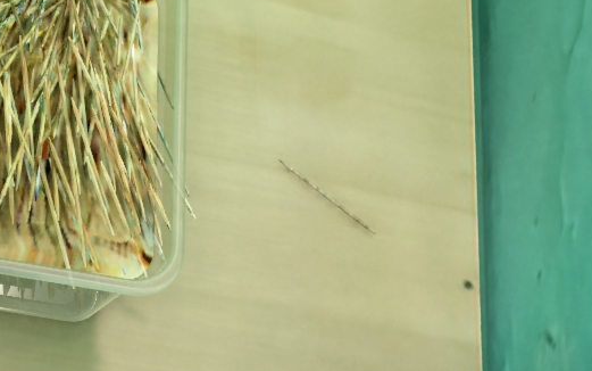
Of the point at (x=21, y=246) and the point at (x=448, y=304), which sits deeper in the scene?
1) the point at (x=448, y=304) 2) the point at (x=21, y=246)
=> 1) the point at (x=448, y=304)
Could you estimate how far the point at (x=238, y=123) is from the camera?
1) 41.5 in 2) 19.3 in 3) 28.3 in
=> 1) 41.5 in
Estimate how far from the lens the point at (x=205, y=293) is.
1) 122.6 in 2) 69.6 in 3) 39.5 in
=> 3) 39.5 in
need distance the point at (x=456, y=21) to the point at (x=255, y=153)
1) 12.0 in 2) 3.0 in 3) 6.0 in 4) 1.5 in
=> 3) 6.0 in
Which sits further from the lens, the point at (x=68, y=10) or the point at (x=456, y=21)?
1) the point at (x=68, y=10) 2) the point at (x=456, y=21)
=> 2) the point at (x=456, y=21)
